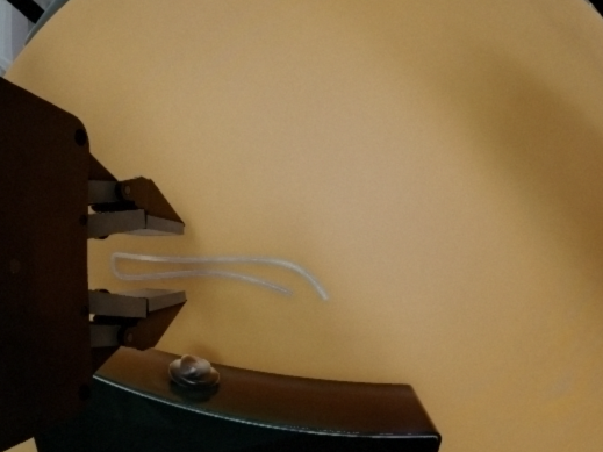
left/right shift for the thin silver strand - Right 2.7 centimeters.
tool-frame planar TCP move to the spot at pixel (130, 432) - Left 5.5 centimeters / down 13.3 centimeters.
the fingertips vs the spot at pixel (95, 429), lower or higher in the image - Higher.
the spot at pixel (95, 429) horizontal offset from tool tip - Left 9.4 centimeters.
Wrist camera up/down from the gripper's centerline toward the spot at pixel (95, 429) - Down.
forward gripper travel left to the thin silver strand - 2.4 centimeters.
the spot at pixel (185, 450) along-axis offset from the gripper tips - 2.4 centimeters.
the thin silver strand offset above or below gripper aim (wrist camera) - Down 0.7 centimeters.
